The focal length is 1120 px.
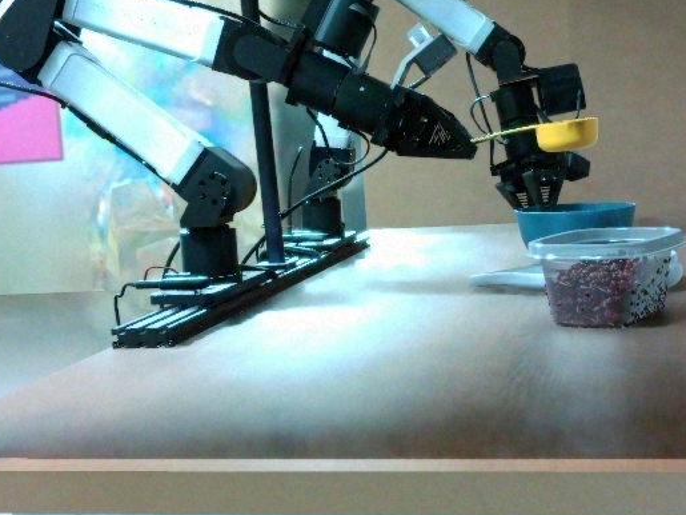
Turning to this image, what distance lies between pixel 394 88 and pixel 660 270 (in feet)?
1.049

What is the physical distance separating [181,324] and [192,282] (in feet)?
0.322

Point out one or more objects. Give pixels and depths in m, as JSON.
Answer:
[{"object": "white kitchen scale", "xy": [498, 279], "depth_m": 1.269}, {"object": "yellow measuring scoop", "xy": [552, 136], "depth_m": 1.154}, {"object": "clear plastic container", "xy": [609, 258], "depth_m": 0.966}]

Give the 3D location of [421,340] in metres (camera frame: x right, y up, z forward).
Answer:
(0.070, -0.074, 0.999)

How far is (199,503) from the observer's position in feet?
2.095

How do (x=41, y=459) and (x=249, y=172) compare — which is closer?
(x=41, y=459)

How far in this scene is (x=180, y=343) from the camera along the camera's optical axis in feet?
3.501

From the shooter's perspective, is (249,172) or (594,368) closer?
(594,368)

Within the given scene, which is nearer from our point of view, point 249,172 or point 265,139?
point 249,172

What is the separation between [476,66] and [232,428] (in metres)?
1.587

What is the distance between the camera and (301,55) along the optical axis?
1.186 metres

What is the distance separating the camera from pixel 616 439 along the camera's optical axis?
25.45 inches

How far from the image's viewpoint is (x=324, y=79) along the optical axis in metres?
1.176

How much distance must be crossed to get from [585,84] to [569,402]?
151.0 cm

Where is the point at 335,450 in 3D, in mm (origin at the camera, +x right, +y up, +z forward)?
(-5, -113, 661)

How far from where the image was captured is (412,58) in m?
1.161

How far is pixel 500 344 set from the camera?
0.957 m

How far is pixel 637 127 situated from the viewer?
2141 millimetres
